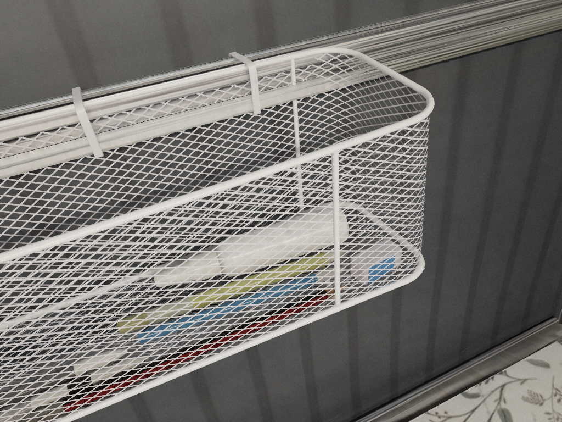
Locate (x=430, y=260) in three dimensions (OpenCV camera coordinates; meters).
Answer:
(0.162, 0.054, 0.480)

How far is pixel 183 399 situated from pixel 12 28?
346 millimetres

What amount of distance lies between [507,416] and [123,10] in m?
0.584

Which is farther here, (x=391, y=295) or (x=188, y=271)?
(x=391, y=295)

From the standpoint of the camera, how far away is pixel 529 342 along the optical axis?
0.630 metres

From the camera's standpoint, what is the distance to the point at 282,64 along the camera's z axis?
0.267 meters

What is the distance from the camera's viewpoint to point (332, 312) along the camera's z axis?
0.245m

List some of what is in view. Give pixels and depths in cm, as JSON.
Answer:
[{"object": "white mesh hanging basket", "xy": [218, 355], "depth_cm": 22.8}]

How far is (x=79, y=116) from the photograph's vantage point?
0.747 ft

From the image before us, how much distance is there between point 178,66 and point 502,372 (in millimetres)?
558

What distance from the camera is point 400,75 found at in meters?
0.230

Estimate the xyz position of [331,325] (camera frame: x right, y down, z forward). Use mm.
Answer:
(53, 121, 467)

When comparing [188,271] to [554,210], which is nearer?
[188,271]

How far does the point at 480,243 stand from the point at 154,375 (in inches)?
15.99

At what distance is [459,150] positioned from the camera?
409 mm

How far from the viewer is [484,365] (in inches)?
24.01

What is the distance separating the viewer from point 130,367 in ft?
0.744

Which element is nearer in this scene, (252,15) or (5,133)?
(5,133)
